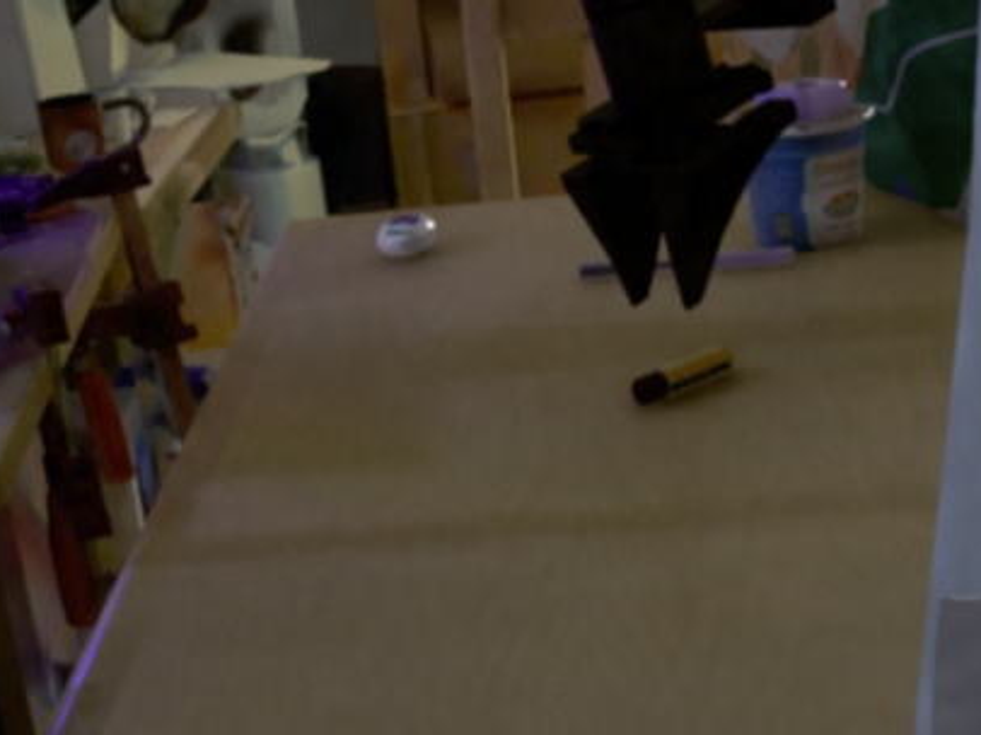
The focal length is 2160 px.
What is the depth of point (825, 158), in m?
1.404
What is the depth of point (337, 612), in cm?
93.7
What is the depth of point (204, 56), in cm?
247.0
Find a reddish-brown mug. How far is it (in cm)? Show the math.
Position in the image: (71, 148)
Opposite edges: (43, 138), (101, 125)
Size in the image = sqrt((101 - 43)^2 + (138 - 125)^2) = 59 px
Physical size: about 5.3 cm
Depth = focal length * physical size / size in the image = 2160 * 5.3 / 59 = 194.0 cm
